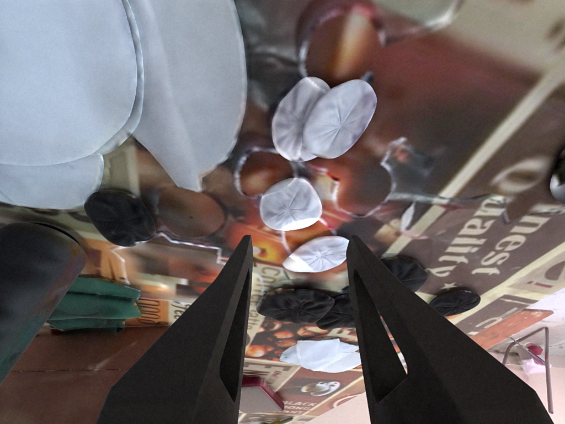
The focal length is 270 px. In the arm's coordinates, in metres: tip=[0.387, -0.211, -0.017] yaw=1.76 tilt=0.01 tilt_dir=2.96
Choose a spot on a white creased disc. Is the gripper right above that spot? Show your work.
White creased disc: at (326, 136)
Spot straight below the gripper: (297, 210)
Offset right in the picture ≈ 0.010 m
Offset up in the picture ≈ 0.045 m
Picture right, in the arm's axes = (cos(yaw), sin(yaw)) = (cos(1.76), sin(1.76)) = (-0.188, 0.982)
Picture up, in the arm's axes = (-sin(yaw), cos(yaw)) = (-0.982, -0.188)
Move = offset right · picture right + offset up · picture up = 0.010 · (-0.188, 0.982) + 0.045 · (-0.982, -0.188) = (-0.046, 0.001) m
Target = tip + move = (0.387, -0.211) + (-0.046, 0.001) = (0.341, -0.210) m
Length of the move = √((-0.046)² + 0.001²) = 0.046 m
Lined up (within 0.02 m)? 0.046 ≥ 0.02, so no
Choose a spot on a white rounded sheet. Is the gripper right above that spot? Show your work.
White rounded sheet: at (203, 78)
Spot straight below the gripper: (297, 210)
Offset right in the picture ≈ -0.039 m
Offset up in the picture ≈ 0.064 m
Picture right, in the arm's axes = (cos(yaw), sin(yaw)) = (cos(1.76), sin(1.76)) = (-0.188, 0.982)
Picture up, in the arm's axes = (-sin(yaw), cos(yaw)) = (-0.982, -0.188)
Move = offset right · picture right + offset up · picture up = -0.039 · (-0.188, 0.982) + 0.064 · (-0.982, -0.188) = (-0.056, -0.050) m
Target = tip + move = (0.387, -0.211) + (-0.056, -0.050) = (0.331, -0.261) m
Length of the move = √((-0.056)² + (-0.050)²) = 0.075 m
Lined up (within 0.02 m)? 0.075 ≥ 0.02, so no
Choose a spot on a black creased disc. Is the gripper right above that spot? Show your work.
Black creased disc: at (272, 300)
Spot straight below the gripper: (297, 210)
Offset right in the picture ≈ -0.016 m
Offset up in the picture ≈ -0.098 m
Picture right, in the arm's axes = (cos(yaw), sin(yaw)) = (cos(1.76), sin(1.76)) = (-0.188, 0.982)
Picture up, in the arm's axes = (-sin(yaw), cos(yaw)) = (-0.982, -0.188)
Move = offset right · picture right + offset up · picture up = -0.016 · (-0.188, 0.982) + (-0.098) · (-0.982, -0.188) = (0.099, 0.003) m
Target = tip + move = (0.387, -0.211) + (0.099, 0.003) = (0.486, -0.208) m
Length of the move = √(0.099² + 0.003²) = 0.099 m
Lined up (within 0.02 m)? 0.099 ≥ 0.02, so no
